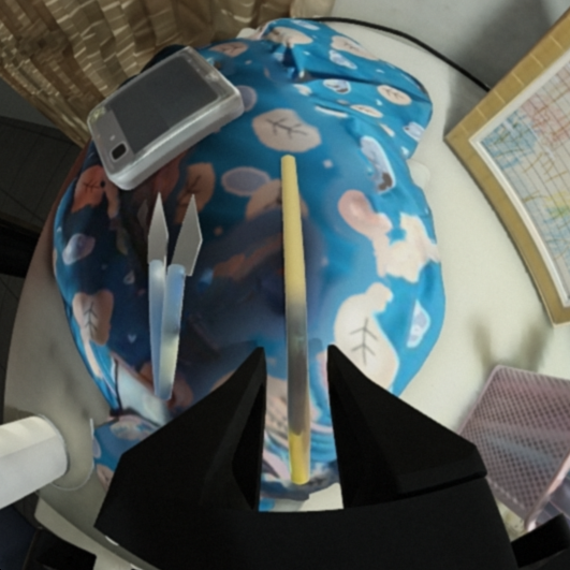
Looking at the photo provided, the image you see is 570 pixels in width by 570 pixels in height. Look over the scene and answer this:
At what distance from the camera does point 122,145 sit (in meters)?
0.127

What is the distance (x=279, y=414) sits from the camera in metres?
0.125

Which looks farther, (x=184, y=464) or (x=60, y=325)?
(x=60, y=325)

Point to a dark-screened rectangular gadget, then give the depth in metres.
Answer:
(163, 120), 0.128 metres

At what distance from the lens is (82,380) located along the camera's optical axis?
0.490ft

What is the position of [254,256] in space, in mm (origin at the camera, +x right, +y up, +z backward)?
(-14, 14, -133)

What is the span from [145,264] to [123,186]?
46 mm

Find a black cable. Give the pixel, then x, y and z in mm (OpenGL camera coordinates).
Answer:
[400,33], at (115, 252, -188)

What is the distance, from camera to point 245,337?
12.9 cm

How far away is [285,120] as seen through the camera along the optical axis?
141 mm

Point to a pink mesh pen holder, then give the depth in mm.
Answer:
(527, 470), 81 mm

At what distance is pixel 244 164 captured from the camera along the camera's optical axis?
13.9cm

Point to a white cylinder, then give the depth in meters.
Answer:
[37, 461], 0.111 meters

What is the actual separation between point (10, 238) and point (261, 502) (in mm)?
587

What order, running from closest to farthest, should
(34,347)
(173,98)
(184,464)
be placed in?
(184,464) → (173,98) → (34,347)

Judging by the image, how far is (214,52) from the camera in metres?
0.177

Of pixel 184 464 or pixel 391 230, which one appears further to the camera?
pixel 391 230

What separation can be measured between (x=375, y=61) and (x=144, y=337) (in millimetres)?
260

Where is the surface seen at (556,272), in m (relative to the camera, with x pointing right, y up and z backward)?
(0.198, 0.008, -0.139)

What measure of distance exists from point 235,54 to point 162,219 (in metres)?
0.161

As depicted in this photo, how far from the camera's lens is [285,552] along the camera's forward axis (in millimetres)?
29

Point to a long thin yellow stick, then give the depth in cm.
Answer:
[294,347], 12.0 cm
